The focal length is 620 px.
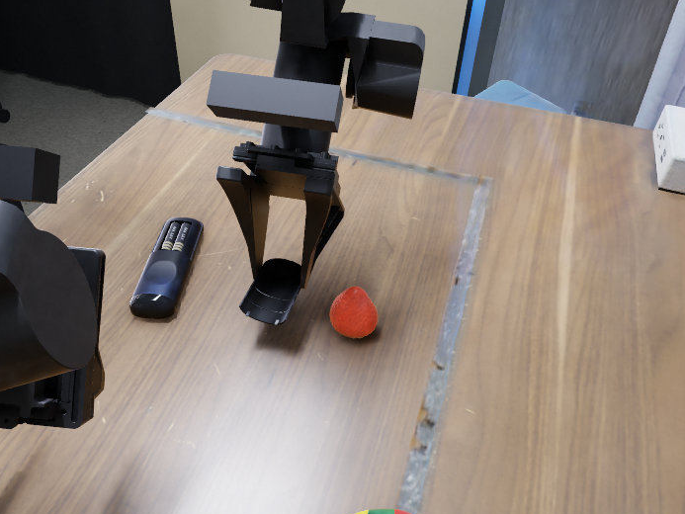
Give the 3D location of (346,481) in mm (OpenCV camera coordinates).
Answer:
(3, 165, 457)

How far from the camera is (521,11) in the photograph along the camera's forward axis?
77.60 inches

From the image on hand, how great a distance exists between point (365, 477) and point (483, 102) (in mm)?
629

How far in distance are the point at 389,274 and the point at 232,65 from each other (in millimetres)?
516

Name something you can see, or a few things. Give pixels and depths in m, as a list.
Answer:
- battery cover [275,300]: 0.544 m
- red strawberry [349,318]: 0.541 m
- remote control [153,298]: 0.559 m

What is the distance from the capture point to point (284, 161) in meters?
0.468

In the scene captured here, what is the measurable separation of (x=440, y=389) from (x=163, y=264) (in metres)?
0.282

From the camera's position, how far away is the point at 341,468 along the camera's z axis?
18.32 inches

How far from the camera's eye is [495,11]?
1.988m

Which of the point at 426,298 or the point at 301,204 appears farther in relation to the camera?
the point at 301,204

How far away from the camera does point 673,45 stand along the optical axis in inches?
34.67

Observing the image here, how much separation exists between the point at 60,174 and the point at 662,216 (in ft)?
6.772

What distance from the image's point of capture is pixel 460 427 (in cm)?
49.7

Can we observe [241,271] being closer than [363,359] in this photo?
No

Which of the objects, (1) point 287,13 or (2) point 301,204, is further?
(2) point 301,204

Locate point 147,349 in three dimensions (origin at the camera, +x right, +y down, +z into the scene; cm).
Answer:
(-17.0, 8.1, 54.1)

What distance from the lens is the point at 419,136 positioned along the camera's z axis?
32.83 inches

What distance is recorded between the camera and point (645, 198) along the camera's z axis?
75.0cm
